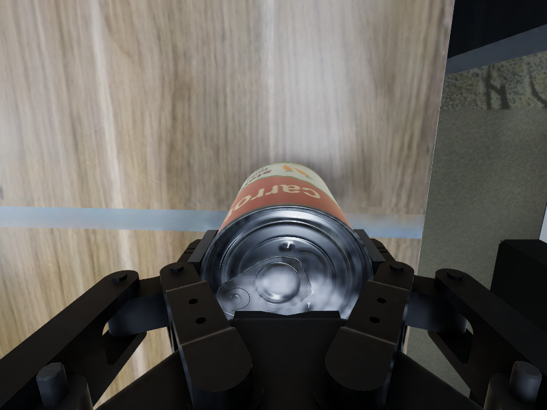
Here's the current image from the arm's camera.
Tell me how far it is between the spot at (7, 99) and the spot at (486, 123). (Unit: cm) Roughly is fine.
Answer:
124 cm
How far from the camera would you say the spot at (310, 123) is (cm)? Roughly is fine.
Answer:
19 cm
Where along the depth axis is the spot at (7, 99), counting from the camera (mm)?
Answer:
198 mm
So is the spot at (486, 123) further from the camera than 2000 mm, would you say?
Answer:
No
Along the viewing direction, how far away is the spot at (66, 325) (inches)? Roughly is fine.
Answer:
3 in
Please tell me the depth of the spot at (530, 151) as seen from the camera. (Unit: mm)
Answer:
1031 mm
